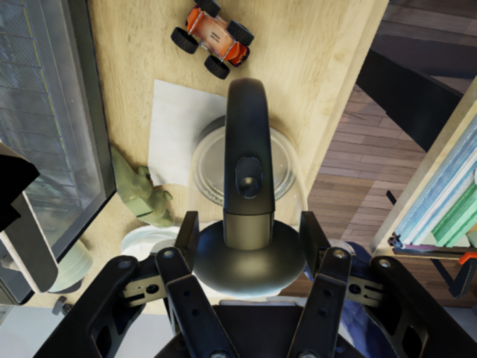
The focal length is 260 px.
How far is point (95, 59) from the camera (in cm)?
28.2
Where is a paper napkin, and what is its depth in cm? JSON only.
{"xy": [177, 103], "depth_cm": 33.4}
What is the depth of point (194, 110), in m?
0.340
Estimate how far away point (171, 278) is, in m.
0.105
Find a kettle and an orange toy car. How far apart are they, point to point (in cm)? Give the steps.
Kettle: at (242, 249), depth ≈ 21.2 cm
Orange toy car: at (221, 42), depth ≈ 27.3 cm
Gap across the image ≈ 20.5 cm
Depth gap = 27.3 - 21.2 = 6.1 cm
Total distance = √(gap across the image² + depth gap²) = √(20.5² + 6.1²) = 21.4 cm
